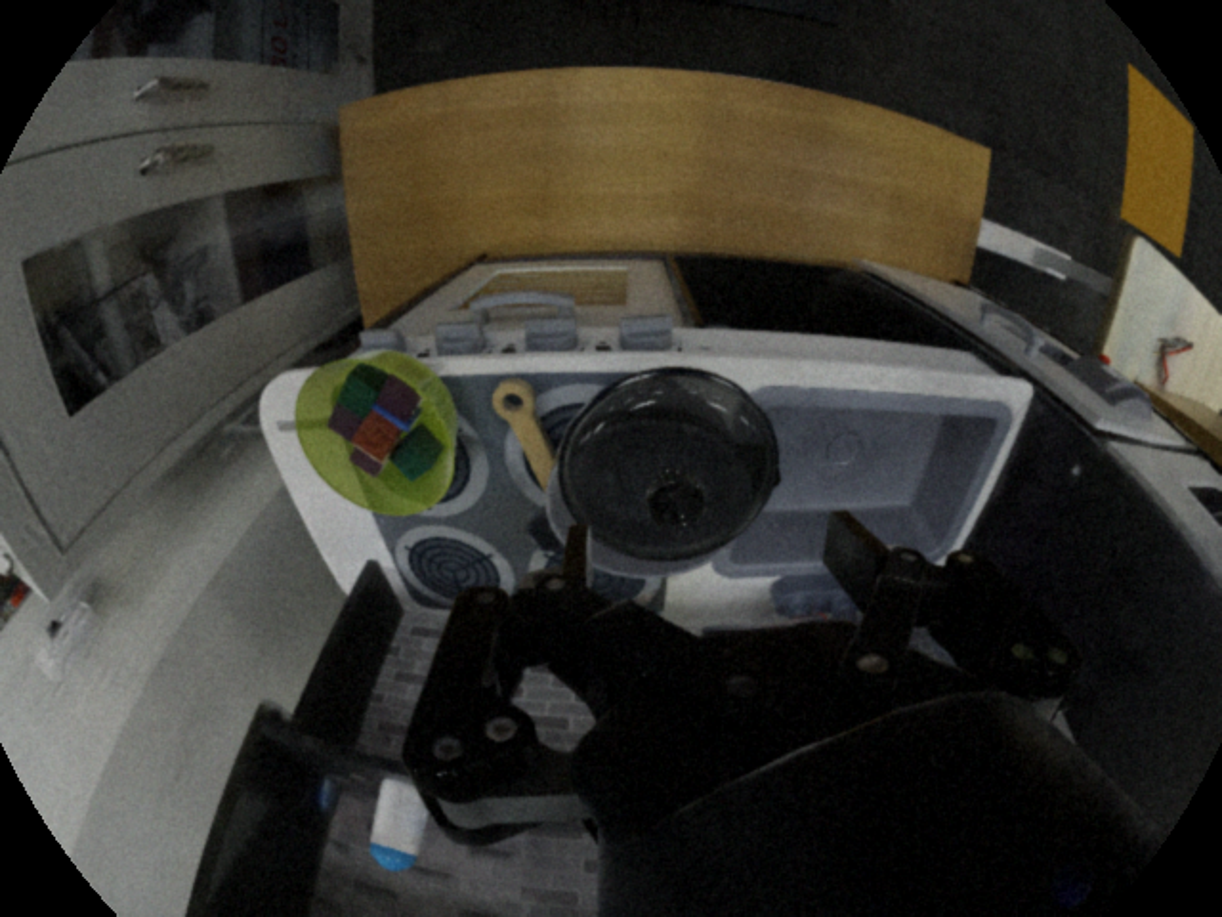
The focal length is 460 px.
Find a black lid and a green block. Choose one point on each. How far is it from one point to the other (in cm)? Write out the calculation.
Black lid: pixel (659, 434), depth ≈ 22.5 cm
Green block: pixel (415, 455), depth ≈ 29.4 cm
Gap in the image plane ≈ 15.6 cm
Depth gap = 29.4 - 22.5 = 6.9 cm
Total distance = √(gap in the image plane² + depth gap²) = √(15.6² + 6.9²) = 17.1 cm
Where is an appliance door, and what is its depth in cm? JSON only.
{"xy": [1108, 409], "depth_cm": 22.9}
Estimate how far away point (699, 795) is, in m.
0.055
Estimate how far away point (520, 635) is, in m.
0.107
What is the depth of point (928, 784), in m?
0.028
